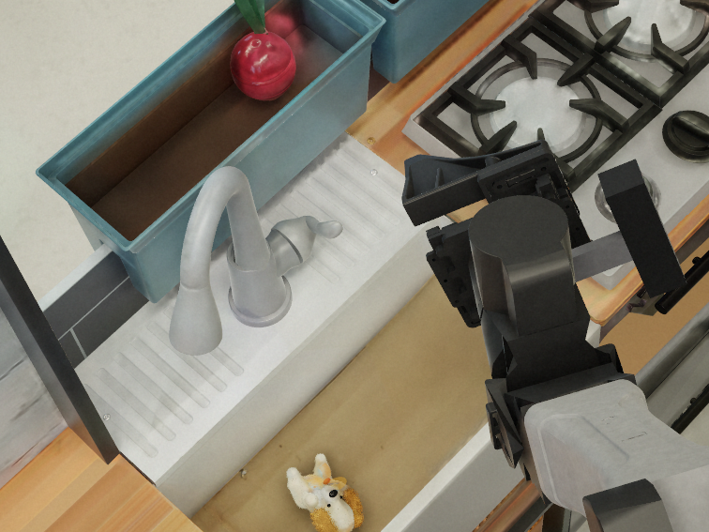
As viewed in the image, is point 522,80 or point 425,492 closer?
point 425,492

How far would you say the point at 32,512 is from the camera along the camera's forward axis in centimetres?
118.7

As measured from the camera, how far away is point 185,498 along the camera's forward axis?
1.261 meters

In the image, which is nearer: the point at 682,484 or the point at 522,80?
the point at 682,484

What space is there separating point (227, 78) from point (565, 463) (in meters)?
0.516

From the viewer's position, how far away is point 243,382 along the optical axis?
4.032 ft

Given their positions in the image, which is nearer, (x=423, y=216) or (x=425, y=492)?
(x=423, y=216)

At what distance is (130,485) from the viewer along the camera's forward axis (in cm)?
119.2

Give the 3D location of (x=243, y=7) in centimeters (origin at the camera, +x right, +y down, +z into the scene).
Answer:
(-8.2, -19.0, 117.2)

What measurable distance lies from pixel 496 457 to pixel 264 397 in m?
0.188

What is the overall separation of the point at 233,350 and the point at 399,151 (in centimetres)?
22.3

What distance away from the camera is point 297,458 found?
51.32 inches

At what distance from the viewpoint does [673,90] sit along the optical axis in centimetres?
130.7

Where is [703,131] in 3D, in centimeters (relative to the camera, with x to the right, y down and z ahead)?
(27.8, -10.7, 126.8)

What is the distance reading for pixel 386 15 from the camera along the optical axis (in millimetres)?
1218

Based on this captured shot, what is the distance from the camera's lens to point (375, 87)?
4.412 ft

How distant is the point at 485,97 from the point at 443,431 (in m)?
0.279
